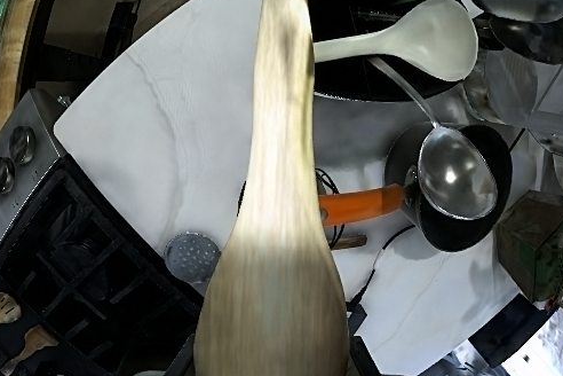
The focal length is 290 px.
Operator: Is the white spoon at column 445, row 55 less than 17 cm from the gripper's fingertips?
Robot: no
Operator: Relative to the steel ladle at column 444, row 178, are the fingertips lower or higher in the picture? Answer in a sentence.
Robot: In the picture, the fingertips appear lower than the steel ladle at column 444, row 178.
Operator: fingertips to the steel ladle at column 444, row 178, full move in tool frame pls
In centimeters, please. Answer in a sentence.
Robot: Go 13.2 cm to the right, 7.9 cm up and 10.5 cm forward.
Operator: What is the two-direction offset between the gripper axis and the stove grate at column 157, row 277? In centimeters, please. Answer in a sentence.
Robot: The alignment correction needed for the stove grate at column 157, row 277 in the end effector's frame is 17.9 cm to the left and 5.6 cm down.
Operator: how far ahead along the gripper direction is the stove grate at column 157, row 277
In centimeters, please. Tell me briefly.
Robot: Close to 27.2 cm.
